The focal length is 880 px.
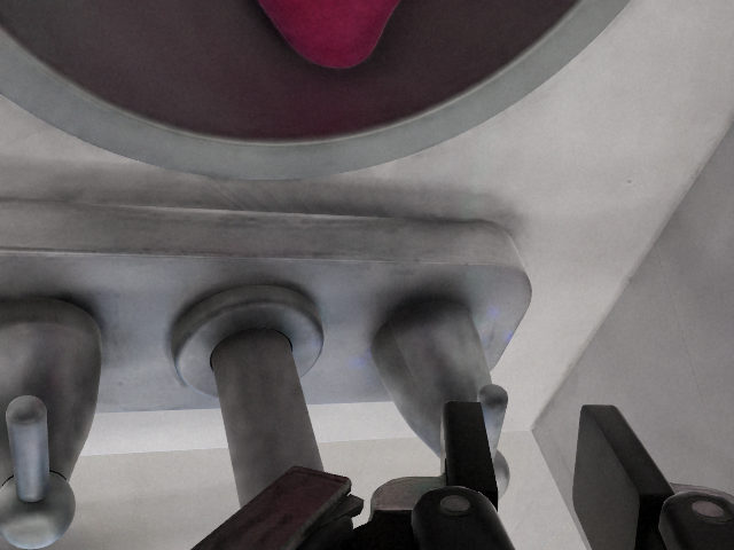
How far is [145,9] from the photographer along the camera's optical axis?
0.199 meters

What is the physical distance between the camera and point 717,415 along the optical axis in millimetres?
238

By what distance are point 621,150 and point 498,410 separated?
85 millimetres

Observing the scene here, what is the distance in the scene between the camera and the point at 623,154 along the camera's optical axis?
0.764 feet

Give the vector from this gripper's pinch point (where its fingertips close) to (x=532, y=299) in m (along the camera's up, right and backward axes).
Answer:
(0.026, 0.020, -0.098)

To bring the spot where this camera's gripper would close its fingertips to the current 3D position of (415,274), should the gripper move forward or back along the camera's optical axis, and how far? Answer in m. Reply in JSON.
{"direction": "forward", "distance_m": 0.053}

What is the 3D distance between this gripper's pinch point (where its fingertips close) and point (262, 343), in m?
0.071

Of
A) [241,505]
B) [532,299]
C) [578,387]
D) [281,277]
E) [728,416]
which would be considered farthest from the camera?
[578,387]

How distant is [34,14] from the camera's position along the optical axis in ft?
0.571

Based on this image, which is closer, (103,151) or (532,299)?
(103,151)

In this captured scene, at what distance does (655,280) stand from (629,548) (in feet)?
0.463

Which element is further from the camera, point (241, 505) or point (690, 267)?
point (690, 267)

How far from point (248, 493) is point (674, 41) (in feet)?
0.474

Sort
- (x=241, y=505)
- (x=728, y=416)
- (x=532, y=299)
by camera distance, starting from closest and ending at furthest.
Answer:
(x=241, y=505) < (x=728, y=416) < (x=532, y=299)

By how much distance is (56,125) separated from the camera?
0.589 feet

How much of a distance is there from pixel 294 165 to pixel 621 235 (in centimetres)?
10.7

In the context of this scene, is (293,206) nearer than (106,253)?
No

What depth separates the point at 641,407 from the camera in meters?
0.267

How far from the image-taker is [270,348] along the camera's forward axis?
8.20 inches

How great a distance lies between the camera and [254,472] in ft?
0.610

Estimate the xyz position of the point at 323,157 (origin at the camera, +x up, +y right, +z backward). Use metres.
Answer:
(0.027, -0.010, -0.203)

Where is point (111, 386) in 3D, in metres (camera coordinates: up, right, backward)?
(-0.028, -0.064, -0.221)

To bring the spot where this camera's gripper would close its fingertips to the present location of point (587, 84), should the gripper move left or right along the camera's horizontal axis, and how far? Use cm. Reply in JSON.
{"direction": "right", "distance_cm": 2.3}

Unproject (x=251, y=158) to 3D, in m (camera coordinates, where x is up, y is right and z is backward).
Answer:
(0.026, -0.026, -0.198)

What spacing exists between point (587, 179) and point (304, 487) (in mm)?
147

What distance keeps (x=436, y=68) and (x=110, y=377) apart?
11.0 centimetres

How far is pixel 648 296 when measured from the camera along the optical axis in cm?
26.5
